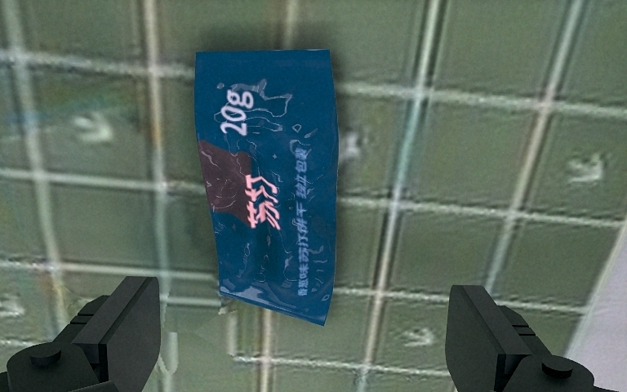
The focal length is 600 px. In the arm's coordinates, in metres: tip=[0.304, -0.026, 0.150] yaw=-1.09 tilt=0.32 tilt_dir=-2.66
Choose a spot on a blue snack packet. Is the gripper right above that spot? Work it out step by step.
Blue snack packet: pixel (293, 107)
Spot straight below the gripper: (308, 150)
Gap right in the picture ≈ -0.006 m
Gap up in the picture ≈ 0.017 m
Picture right, in the arm's axes = (cos(yaw), sin(yaw)) = (cos(-1.09), sin(-1.09)) = (0.462, -0.887)
Picture up, in the arm's axes = (-sin(yaw), cos(yaw)) = (0.887, 0.462)
Move = gap right × picture right + gap up × picture up = -0.006 × (0.462, -0.887) + 0.017 × (0.887, 0.462) = (0.012, 0.013) m
New position = tip + move = (0.304, -0.026) + (0.012, 0.013) = (0.316, -0.013) m
Length of the move = √(0.012² + 0.013²) = 0.018 m
Lined up (within 0.02 m)? 0.018 < 0.02, so yes
